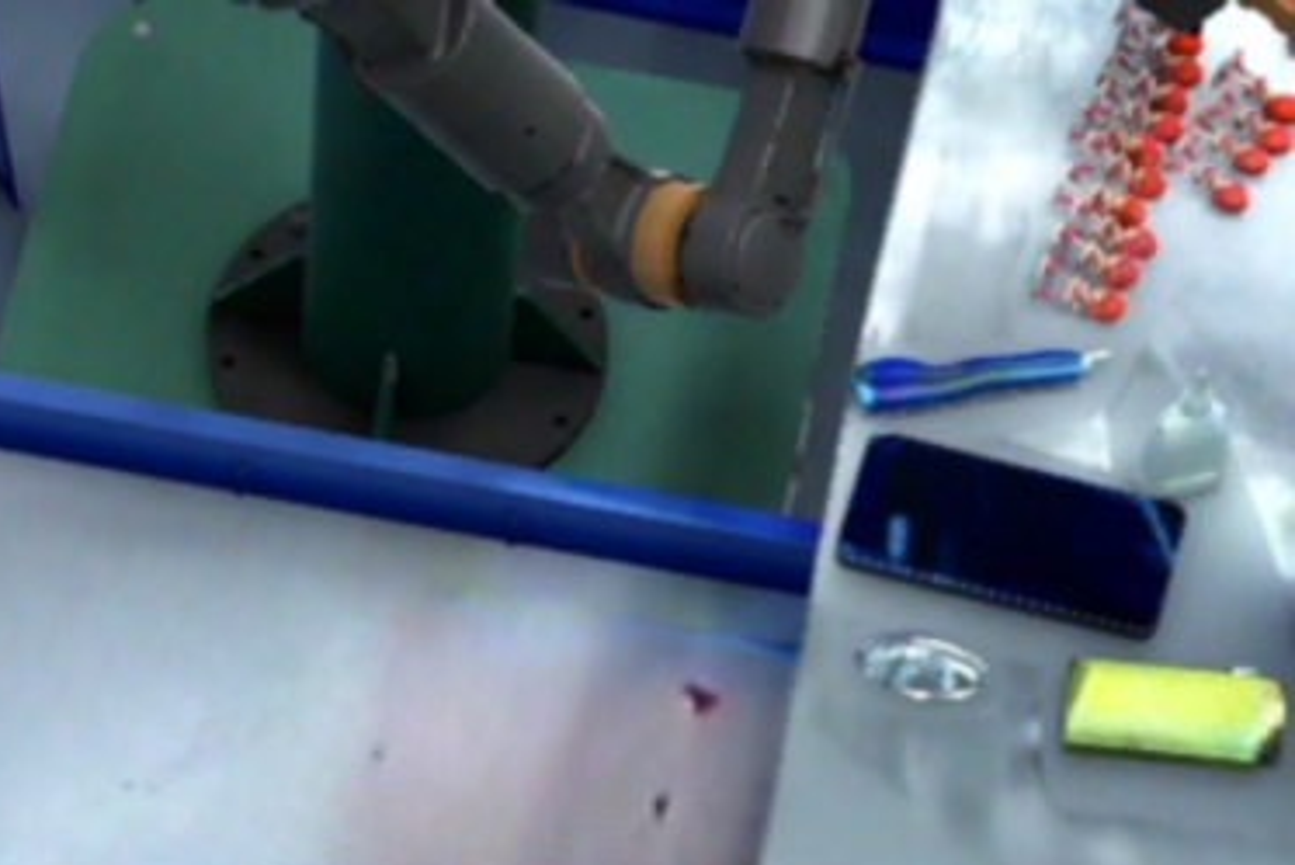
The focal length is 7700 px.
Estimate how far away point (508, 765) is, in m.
4.26
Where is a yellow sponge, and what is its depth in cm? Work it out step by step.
Position in the image: (1112, 696)
Opposite edges: (1065, 705), (1284, 728)
Apparent size = sqrt((1284 - 1065)^2 + (728 - 705)^2) = 220 px
True size: about 11.4 cm
Distance from the camera = focal length * true size / apparent size = 7700 * 11.4 / 220 = 399.0 cm
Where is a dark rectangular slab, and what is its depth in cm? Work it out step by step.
Position in the image: (1078, 557)
Opposite edges: (851, 496), (1173, 576)
Apparent size = sqrt((1173 - 851)^2 + (576 - 496)^2) = 332 px
True size: about 17.5 cm
Distance from the camera = focal length * true size / apparent size = 7700 * 17.5 / 332 = 405.9 cm
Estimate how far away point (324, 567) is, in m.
4.34
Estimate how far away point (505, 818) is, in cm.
424.5
